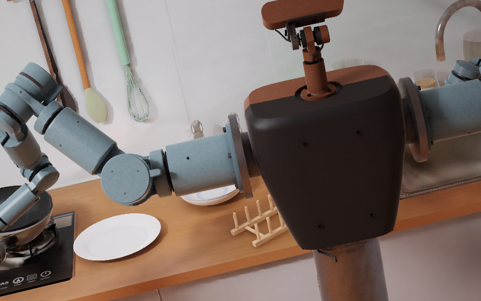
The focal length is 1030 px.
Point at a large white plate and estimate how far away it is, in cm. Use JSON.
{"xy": [118, 230], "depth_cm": 299.6}
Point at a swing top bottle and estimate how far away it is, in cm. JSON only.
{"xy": [198, 131], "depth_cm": 323.8}
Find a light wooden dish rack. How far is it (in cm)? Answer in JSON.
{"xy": [274, 233], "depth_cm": 278.3}
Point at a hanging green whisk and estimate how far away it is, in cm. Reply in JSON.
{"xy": [113, 9], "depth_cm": 310.7}
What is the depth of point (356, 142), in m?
1.895
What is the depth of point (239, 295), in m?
2.795
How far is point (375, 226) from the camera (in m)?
1.975
